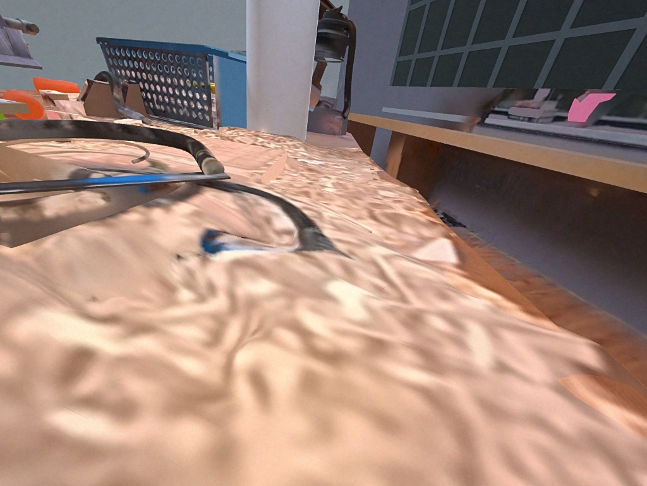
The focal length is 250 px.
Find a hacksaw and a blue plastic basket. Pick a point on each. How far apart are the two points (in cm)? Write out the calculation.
Hacksaw: pixel (93, 130), depth ≈ 16.6 cm
Blue plastic basket: pixel (228, 84), depth ≈ 43.3 cm
Difference across the image ≈ 19.7 cm
Depth difference = 43.3 - 16.6 = 26.7 cm
Total distance = sqrt(difference across the image^2 + depth difference^2) = sqrt(19.7^2 + 26.7^2) = 33.2 cm
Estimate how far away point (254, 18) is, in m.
0.36
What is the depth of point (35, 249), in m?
0.09
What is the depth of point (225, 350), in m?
0.09
